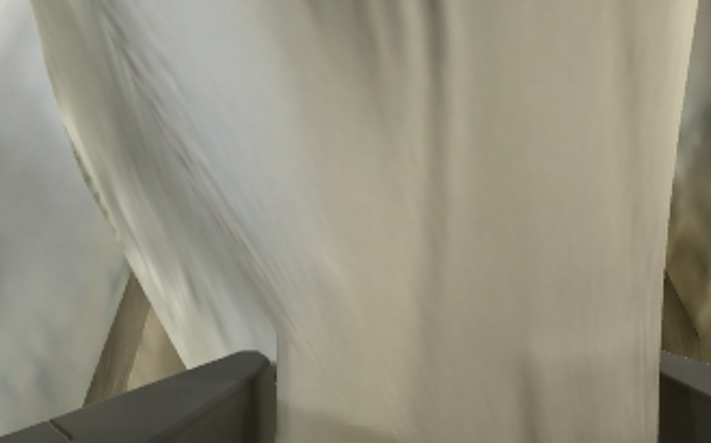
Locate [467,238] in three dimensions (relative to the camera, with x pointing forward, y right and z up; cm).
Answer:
(9.1, 1.0, -0.2)

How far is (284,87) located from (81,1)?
3.2 cm

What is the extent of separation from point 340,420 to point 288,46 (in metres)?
0.038

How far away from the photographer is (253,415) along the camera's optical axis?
0.300 feet

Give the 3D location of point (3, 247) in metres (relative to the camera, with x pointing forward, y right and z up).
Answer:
(0.213, -0.074, -0.005)

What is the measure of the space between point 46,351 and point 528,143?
175mm

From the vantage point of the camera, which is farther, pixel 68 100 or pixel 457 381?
pixel 68 100

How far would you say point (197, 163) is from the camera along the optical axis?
97 millimetres

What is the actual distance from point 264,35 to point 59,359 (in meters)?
0.169

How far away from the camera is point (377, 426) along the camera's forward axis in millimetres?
85

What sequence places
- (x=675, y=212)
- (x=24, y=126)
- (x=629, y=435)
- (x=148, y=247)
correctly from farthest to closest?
1. (x=675, y=212)
2. (x=24, y=126)
3. (x=148, y=247)
4. (x=629, y=435)

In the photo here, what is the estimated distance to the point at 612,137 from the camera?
9.6cm

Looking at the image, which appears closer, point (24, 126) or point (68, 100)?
point (68, 100)

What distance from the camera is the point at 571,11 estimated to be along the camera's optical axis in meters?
0.104

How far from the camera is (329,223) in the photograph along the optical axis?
93 millimetres

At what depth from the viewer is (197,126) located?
98 millimetres

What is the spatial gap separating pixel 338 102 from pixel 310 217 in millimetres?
13

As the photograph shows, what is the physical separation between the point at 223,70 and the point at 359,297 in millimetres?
28

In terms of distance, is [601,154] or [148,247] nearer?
[601,154]

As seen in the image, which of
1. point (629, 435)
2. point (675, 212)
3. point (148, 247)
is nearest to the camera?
point (629, 435)

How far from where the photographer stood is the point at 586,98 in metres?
0.098

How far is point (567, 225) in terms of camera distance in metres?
0.091

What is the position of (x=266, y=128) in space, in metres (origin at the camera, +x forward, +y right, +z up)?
(0.097, -0.009, 0.009)
